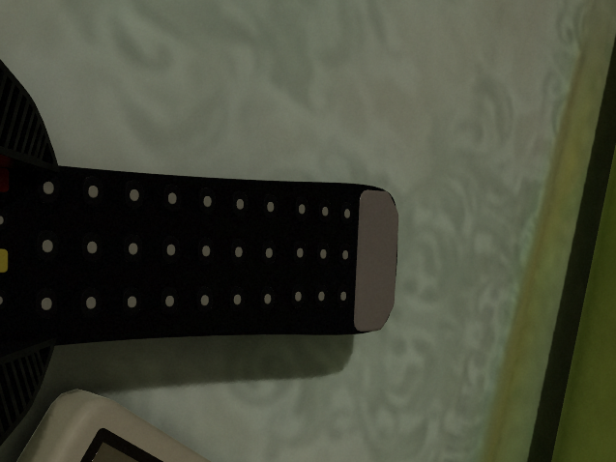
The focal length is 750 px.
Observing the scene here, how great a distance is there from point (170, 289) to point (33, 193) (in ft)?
0.14

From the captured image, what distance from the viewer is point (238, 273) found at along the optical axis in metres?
0.21

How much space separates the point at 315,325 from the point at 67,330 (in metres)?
0.08

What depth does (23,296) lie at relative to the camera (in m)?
0.17

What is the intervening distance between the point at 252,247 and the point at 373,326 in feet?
0.19

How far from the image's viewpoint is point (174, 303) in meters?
0.20

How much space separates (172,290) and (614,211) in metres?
0.26

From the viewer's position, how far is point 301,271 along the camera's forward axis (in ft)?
0.76

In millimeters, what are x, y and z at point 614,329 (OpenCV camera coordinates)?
(147, 47, 352)

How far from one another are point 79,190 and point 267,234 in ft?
0.19

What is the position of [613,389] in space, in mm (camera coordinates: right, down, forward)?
(143, 74, 342)

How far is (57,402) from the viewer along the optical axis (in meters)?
0.21

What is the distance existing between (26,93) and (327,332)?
0.384ft

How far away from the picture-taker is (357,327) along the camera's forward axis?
9.73 inches

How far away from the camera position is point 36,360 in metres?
0.17

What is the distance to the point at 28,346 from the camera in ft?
0.54

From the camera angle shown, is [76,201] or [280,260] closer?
[76,201]

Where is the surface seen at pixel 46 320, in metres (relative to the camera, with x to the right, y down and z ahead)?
(-0.062, 0.021, 0.178)

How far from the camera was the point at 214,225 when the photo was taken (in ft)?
0.69
